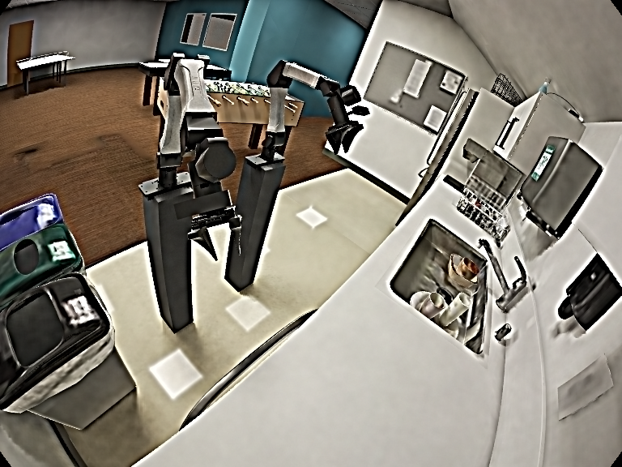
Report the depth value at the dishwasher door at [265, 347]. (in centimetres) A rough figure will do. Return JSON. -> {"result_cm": 59}
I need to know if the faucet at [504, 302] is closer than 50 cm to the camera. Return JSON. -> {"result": false}
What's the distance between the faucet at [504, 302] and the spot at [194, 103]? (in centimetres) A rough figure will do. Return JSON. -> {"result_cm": 122}
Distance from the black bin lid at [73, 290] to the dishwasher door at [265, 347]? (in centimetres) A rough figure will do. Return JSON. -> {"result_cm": 65}
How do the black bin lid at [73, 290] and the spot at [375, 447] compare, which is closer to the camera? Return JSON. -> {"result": "spot at [375, 447]"}
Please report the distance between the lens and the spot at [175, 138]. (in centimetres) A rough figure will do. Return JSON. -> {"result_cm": 65}
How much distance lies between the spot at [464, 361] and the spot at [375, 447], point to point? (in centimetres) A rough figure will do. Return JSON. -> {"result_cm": 40}
